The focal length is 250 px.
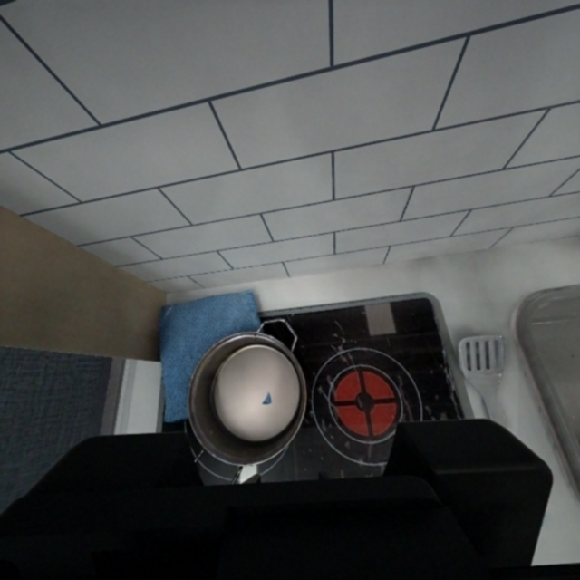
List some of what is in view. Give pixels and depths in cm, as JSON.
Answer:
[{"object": "silver pot", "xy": [211, 408], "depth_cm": 22.9}, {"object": "spatula", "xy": [492, 379], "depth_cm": 20.6}]

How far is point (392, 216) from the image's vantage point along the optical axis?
7.26 inches

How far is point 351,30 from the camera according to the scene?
85mm

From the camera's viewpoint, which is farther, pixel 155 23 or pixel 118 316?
pixel 118 316

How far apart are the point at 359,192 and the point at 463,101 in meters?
0.062

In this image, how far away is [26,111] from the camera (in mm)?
101

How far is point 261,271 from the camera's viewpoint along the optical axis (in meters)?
0.256

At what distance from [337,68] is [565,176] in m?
0.169

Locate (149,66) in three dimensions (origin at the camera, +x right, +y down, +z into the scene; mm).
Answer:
(-51, -80, 90)

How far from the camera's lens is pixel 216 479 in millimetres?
216

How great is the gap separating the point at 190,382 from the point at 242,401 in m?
0.049

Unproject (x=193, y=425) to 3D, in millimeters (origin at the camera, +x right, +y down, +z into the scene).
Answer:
(-77, 108, 200)

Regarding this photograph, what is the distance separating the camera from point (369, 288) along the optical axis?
253 millimetres

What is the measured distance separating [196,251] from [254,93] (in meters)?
0.135

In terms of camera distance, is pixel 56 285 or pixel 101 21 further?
pixel 56 285

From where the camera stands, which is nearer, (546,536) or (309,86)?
(309,86)

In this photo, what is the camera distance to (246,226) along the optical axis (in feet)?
0.599

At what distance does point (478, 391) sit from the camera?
0.206m
